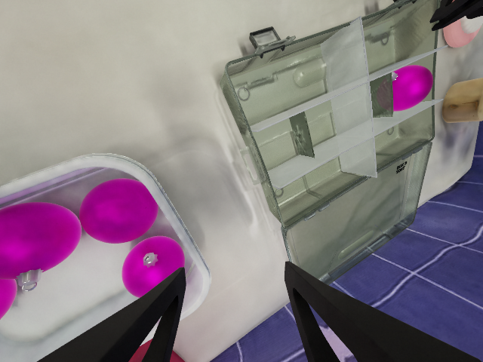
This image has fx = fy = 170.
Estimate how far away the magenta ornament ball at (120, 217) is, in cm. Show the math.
Physical size ≈ 5.5 cm
Endpoints: (98, 184), (135, 239)
Size in pixels = √((135 − 98)² + (239 − 184)²) = 66 px
Depth = focal length × physical size ÷ size in pixels = 170 × 5.5 ÷ 66 = 14.2 cm
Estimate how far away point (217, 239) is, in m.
0.231
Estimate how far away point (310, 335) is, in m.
0.079
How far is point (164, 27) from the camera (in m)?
0.161
